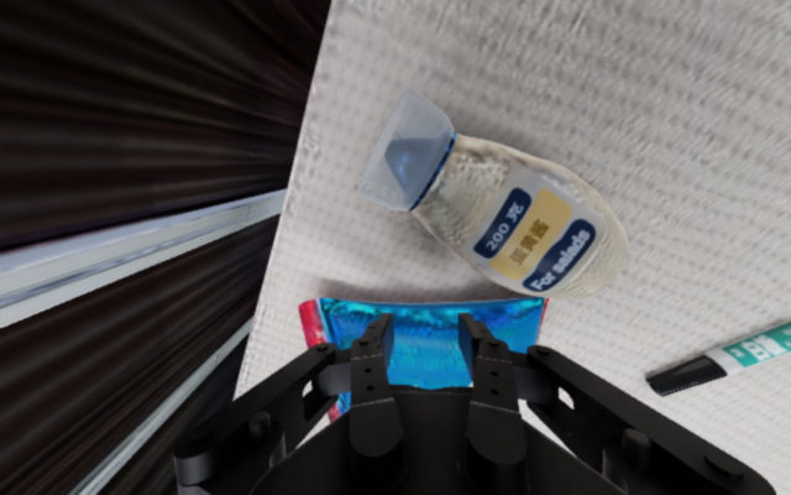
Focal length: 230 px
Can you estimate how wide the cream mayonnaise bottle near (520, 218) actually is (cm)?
~6.8 cm
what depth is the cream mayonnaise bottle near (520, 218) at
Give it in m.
~0.117 m
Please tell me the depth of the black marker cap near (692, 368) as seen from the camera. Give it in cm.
~18.2 cm
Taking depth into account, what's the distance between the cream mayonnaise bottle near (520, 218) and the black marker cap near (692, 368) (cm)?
~21.0 cm
